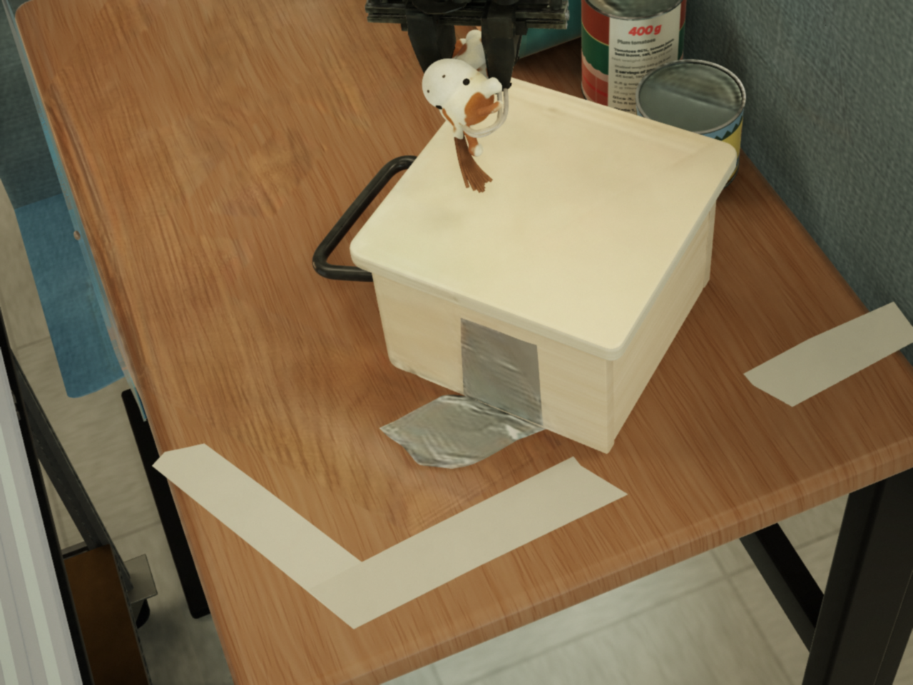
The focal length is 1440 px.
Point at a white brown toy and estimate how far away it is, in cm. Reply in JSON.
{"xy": [472, 98], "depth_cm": 69.0}
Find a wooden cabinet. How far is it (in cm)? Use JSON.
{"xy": [526, 330], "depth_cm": 68.4}
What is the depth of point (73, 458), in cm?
159.1
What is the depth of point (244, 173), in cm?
89.8
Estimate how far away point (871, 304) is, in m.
0.827
